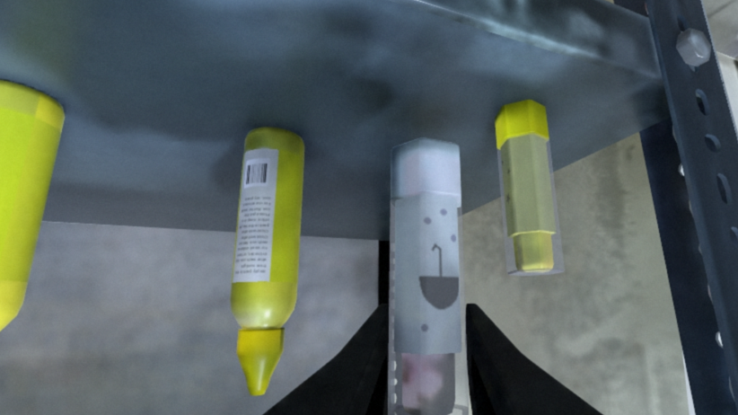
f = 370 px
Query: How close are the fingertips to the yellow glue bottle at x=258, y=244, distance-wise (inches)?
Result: 3.6 in
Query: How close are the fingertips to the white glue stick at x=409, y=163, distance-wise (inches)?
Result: 1.9 in
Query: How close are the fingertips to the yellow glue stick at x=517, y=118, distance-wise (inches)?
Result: 3.9 in
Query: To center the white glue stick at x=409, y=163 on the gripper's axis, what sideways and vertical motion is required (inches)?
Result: 0.2 in left; 1.8 in up
